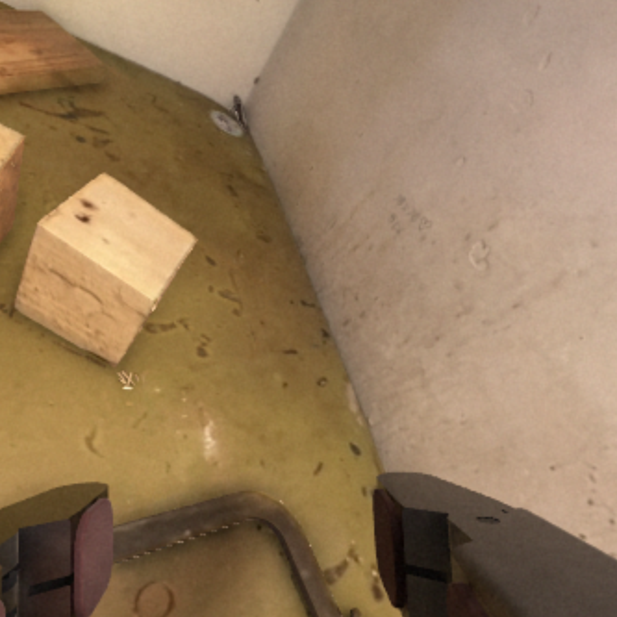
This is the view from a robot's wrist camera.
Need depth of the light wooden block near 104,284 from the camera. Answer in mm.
233

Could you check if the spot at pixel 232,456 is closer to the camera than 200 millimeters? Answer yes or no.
no

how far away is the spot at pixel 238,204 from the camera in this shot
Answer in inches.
19.7

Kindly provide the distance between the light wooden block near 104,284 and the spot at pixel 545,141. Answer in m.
0.316

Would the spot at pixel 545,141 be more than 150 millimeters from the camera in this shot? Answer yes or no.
yes

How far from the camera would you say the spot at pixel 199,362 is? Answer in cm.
32.6

